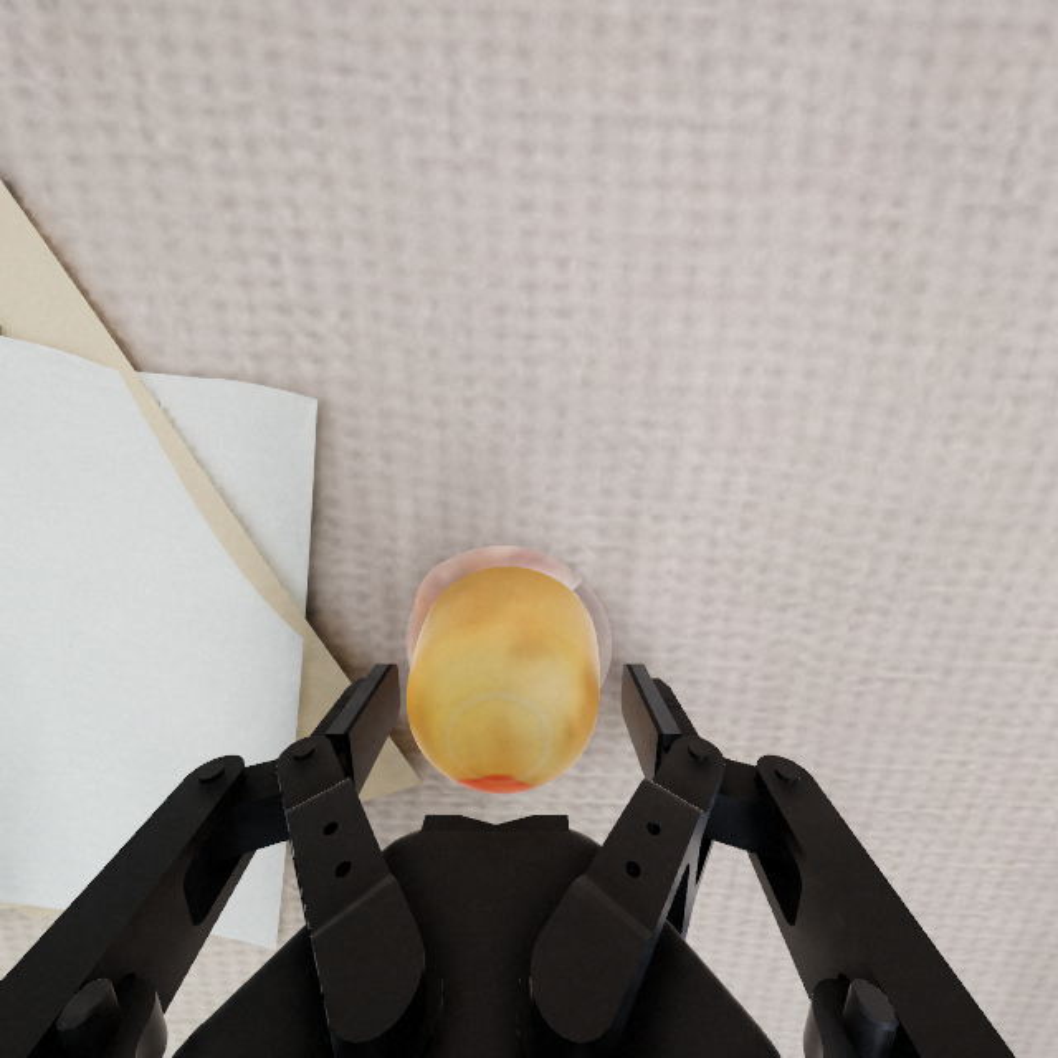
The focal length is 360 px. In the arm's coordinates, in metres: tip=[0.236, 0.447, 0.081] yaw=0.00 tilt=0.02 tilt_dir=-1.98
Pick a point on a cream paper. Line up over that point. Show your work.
Cream paper: pixel (33, 275)
Spot straight below the gripper: (513, 654)
Error right in the image: about -0.163 m
Error up in the image: about 0.147 m
Image right, in the arm's axes = (cos(yaw), sin(yaw)) = (cos(0.00), sin(0.00)) = (1.000, 0.000)
Image up, in the arm's axes = (-sin(yaw), cos(yaw)) = (0.000, 1.000)
Move = error right * image right + error up * image up = -0.163 * (1.000, 0.000) + 0.147 * (0.000, 1.000) = (-0.163, 0.147) m
Target = tip + move = (0.236, 0.447) + (-0.163, 0.147) = (0.073, 0.594) m
Distance to move = sqrt((-0.163)^2 + 0.147^2) = 0.219 m
Lined up to begin with (within 0.02 m)? 0.219 >= 0.02, so no
